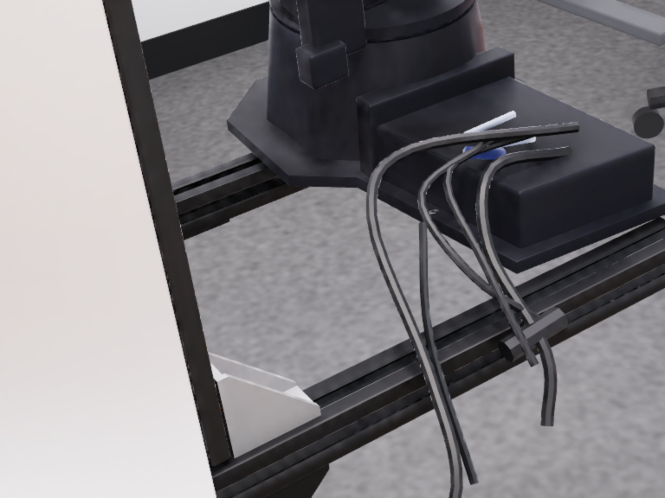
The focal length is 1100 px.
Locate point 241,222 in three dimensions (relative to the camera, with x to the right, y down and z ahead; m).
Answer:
(-0.164, -0.047, 1.985)

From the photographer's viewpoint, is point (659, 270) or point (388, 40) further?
point (388, 40)

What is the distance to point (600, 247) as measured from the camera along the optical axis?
448mm

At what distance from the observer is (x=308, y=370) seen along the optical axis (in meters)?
1.613

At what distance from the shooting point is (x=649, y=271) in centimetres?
45.2

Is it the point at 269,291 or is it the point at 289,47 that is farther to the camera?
the point at 269,291

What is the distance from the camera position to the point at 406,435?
147.7 cm

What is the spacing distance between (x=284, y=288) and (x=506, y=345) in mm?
1405

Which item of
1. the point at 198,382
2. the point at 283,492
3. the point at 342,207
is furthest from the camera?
the point at 342,207

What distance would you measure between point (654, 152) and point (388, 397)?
0.511 ft

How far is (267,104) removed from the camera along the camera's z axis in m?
0.568

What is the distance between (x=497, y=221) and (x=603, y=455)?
3.417 ft

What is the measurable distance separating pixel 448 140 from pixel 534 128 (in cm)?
3.8

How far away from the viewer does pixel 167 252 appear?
12.48 inches

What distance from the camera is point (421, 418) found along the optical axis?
1501 millimetres

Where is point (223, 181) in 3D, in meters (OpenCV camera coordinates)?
(-0.052, -0.032, 0.528)

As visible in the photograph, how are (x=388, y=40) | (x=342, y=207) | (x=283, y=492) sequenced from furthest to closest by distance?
(x=342, y=207) > (x=388, y=40) > (x=283, y=492)

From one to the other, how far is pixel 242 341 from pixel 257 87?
1.126 meters

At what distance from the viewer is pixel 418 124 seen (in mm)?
483

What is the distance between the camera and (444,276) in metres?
1.777

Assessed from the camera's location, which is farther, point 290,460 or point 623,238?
point 623,238

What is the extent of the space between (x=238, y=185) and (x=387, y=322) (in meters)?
1.176

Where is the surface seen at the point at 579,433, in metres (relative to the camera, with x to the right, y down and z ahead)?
(0.324, 0.242, 1.444)
